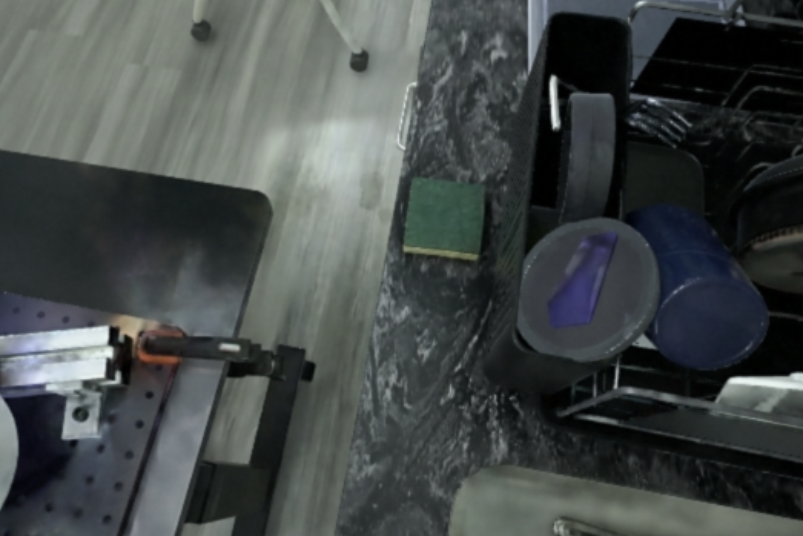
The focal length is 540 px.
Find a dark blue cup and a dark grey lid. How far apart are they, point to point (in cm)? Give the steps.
Dark blue cup: pixel (726, 307), depth ≈ 29.2 cm
Dark grey lid: pixel (594, 180), depth ≈ 31.0 cm
Difference in the image plane ≈ 9.6 cm
Depth difference = 31.0 − 29.2 = 1.8 cm
Distance = √(difference in the image plane² + depth difference²) = √(9.6² + 1.8²) = 9.8 cm
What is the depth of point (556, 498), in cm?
55.2
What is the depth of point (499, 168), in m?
0.534
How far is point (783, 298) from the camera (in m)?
0.464
